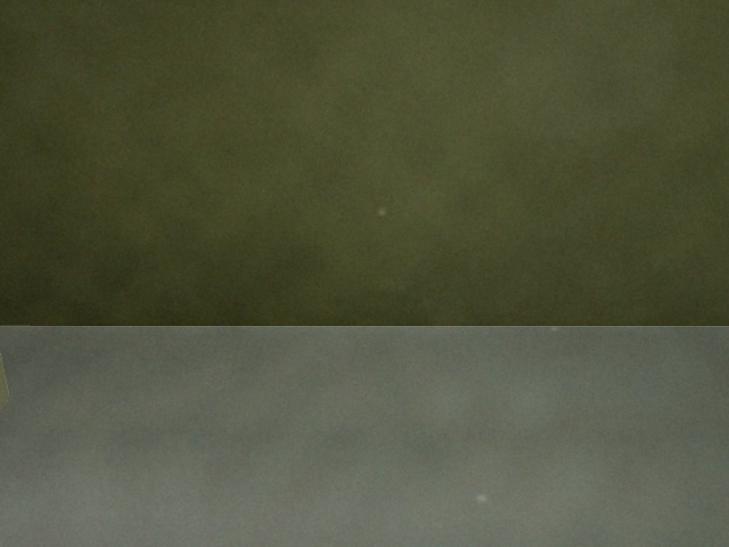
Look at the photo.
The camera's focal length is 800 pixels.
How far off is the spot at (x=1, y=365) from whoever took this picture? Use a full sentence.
The estimated depth of the spot at (x=1, y=365) from the camera is 82 millimeters.
